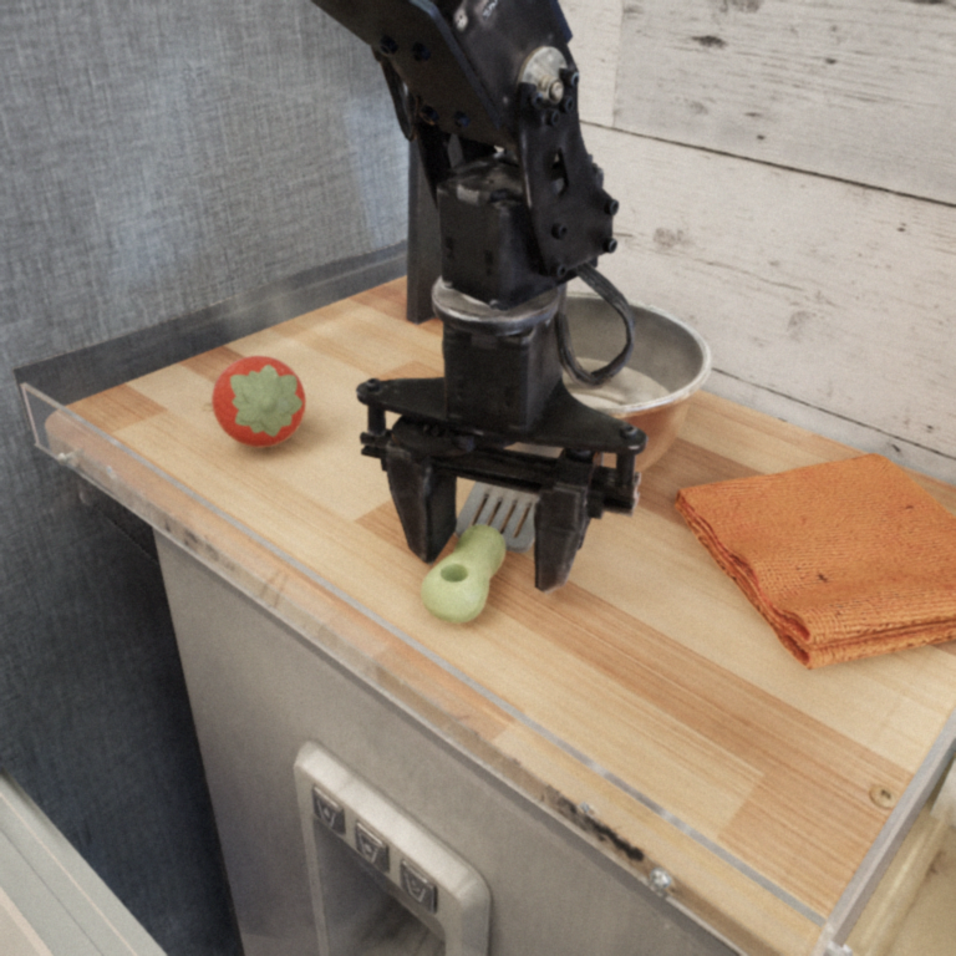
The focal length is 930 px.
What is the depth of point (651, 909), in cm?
30.3
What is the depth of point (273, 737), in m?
0.465
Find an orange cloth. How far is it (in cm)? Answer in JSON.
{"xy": [776, 538], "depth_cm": 36.7}
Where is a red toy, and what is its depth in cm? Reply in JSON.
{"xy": [275, 396], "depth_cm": 41.1}
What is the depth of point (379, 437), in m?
0.334
